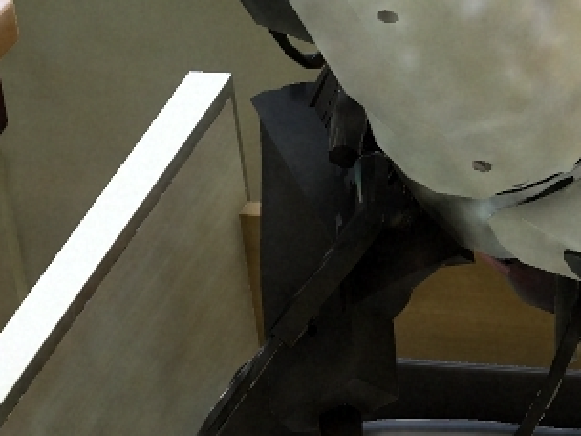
Operator: Give the depth of the spot at (x=81, y=184) relative to the camera.
(A) 2.12 m (B) 1.23 m (C) 3.64 m
Robot: A
Operator: How far off is the spot at (x=81, y=184) from the spot at (x=85, y=119)?
(A) 0.03 m (B) 0.01 m (C) 0.02 m (D) 0.05 m
Robot: D
Operator: Where along the depth axis is the spot at (x=85, y=119), counting from the camera?
(A) 0.49 m (B) 1.01 m (C) 2.09 m
Robot: C
Operator: Estimate, in the real 3D scene, the distance from the spot at (x=333, y=123) to the spot at (x=327, y=377).
(A) 0.09 m (B) 0.05 m
Robot: A
Operator: Say the depth of the spot at (x=327, y=377).
(A) 4.61 m (B) 1.02 m (C) 2.17 m (D) 0.48 m
Robot: B
Operator: Which sits closer to the camera, the spot at (x=333, y=123) or the spot at (x=148, y=64), in this frame?
(A) the spot at (x=333, y=123) (B) the spot at (x=148, y=64)
Robot: A
Operator: Work out how far the spot at (x=10, y=159) is from the camera's viewpoint.
(A) 0.65 m (B) 0.97 m (C) 2.13 m (D) 1.43 m
Robot: C
Operator: Give me the range from the camera to the spot at (x=79, y=23).
(A) 2.05 m (B) 8.16 m (C) 16.27 m (D) 4.09 m
Robot: A
